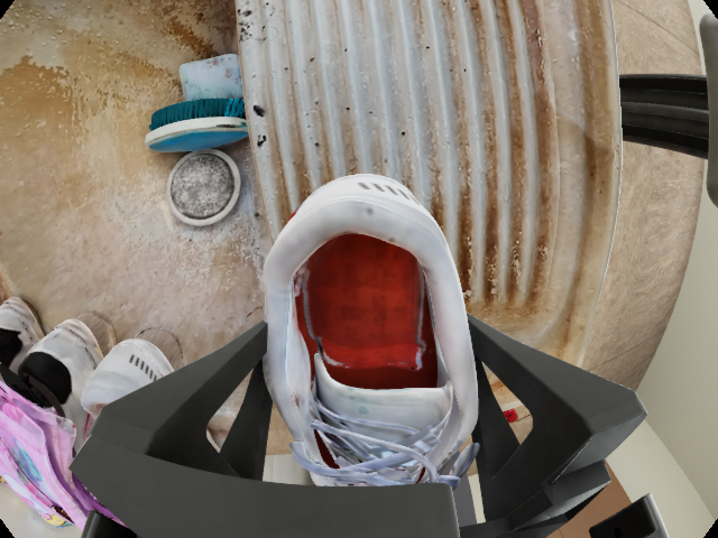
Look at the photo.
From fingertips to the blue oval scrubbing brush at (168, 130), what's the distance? 30.7 centimeters.
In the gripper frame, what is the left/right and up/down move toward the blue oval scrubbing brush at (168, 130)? 20.9 centimeters to the left, then 8.0 centimeters up.
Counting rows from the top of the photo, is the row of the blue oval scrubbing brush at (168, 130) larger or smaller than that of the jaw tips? Smaller.
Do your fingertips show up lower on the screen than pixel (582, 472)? No.
